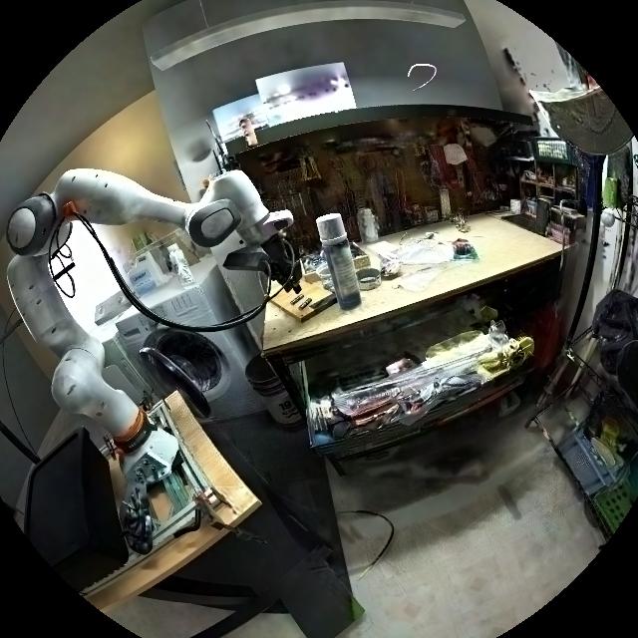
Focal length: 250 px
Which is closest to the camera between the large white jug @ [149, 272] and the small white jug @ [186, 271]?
The small white jug.
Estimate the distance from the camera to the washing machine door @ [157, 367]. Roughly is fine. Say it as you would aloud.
Forty-two inches.
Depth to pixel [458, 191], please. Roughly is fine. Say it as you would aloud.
Forty-two inches.
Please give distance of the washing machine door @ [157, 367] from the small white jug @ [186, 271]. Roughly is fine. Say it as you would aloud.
Twenty inches.
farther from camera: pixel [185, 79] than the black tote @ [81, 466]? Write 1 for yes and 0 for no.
1
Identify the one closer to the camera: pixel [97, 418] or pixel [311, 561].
Pixel [97, 418].
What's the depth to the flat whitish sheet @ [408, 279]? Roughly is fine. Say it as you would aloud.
Twenty-nine inches.
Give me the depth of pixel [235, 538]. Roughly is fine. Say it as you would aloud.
Thirty-five inches.
